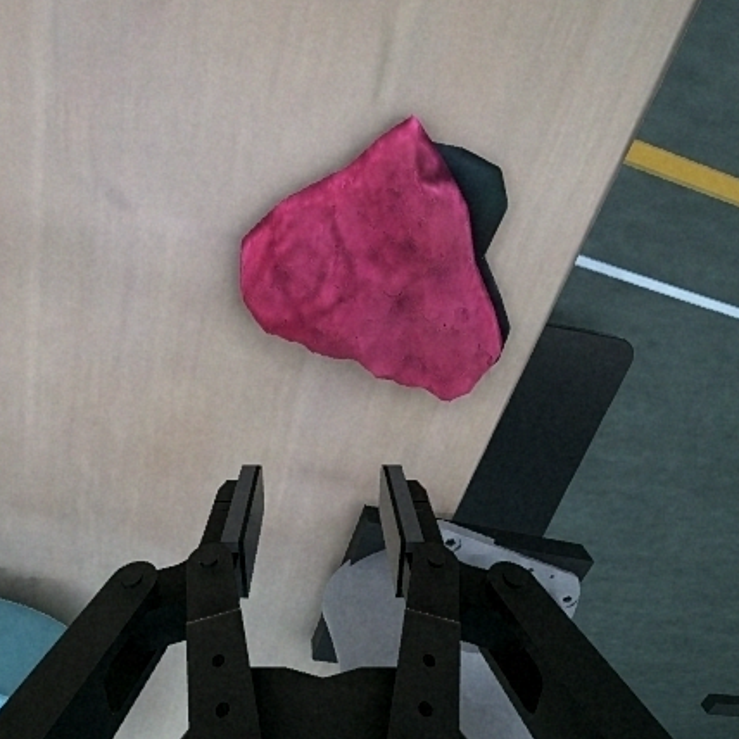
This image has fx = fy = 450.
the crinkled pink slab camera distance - 26 centimetres.
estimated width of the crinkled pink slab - 15 centimetres.
